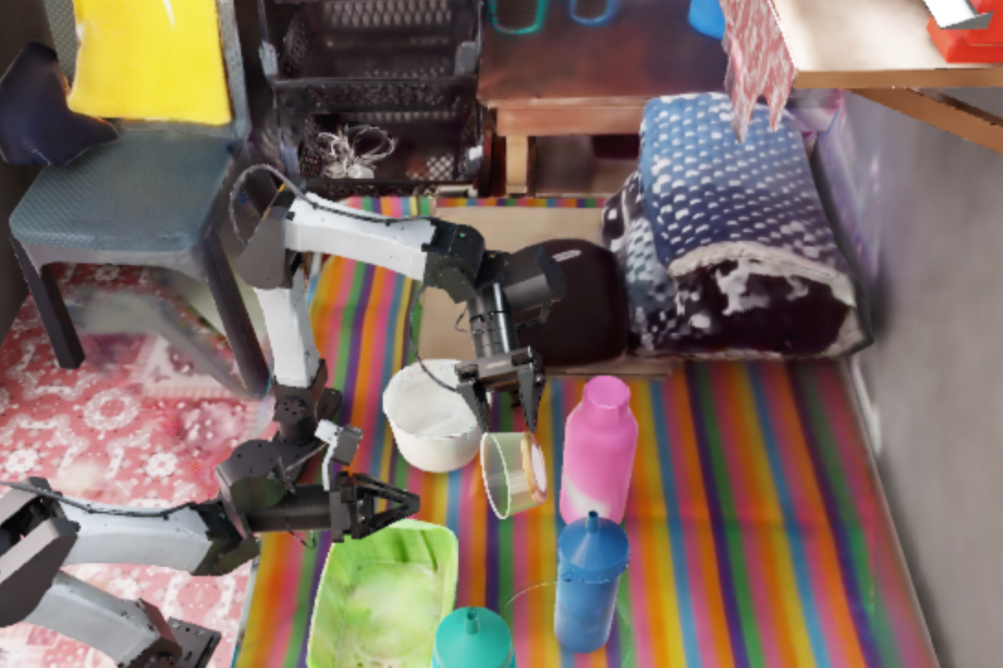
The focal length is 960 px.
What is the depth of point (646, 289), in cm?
158.7
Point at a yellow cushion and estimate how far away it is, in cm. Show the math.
Location: (138, 37)
Endpoints: (77, 37), (219, 37)
Size in pixels = 219 - 77 = 142 px
Real size: about 28.1 cm
Distance from the camera = focal length * real size / size in pixels = 960 * 28.1 / 142 = 190.0 cm
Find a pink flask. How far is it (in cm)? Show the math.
Location: (600, 473)
Endpoints: (565, 448), (634, 453)
Size in pixels = sqrt((634 - 565)^2 + (453 - 448)^2) = 69 px
Real size: about 9.1 cm
Distance from the camera = focal length * real size / size in pixels = 960 * 9.1 / 69 = 126.6 cm
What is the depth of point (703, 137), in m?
1.613
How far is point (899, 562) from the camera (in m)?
1.356
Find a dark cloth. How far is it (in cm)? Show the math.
Location: (30, 138)
Endpoints: (5, 73), (72, 159)
Size in pixels = sqrt((72 - 5)^2 + (159 - 73)^2) = 109 px
Real size: about 22.0 cm
Distance from the camera = focal length * real size / size in pixels = 960 * 22.0 / 109 = 193.8 cm
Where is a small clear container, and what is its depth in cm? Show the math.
Location: (508, 457)
Endpoints: (506, 432), (522, 511)
Size in pixels = sqrt((522 - 506)^2 + (511 - 432)^2) = 81 px
Real size: about 9.7 cm
Distance from the camera = focal length * real size / size in pixels = 960 * 9.7 / 81 = 115.0 cm
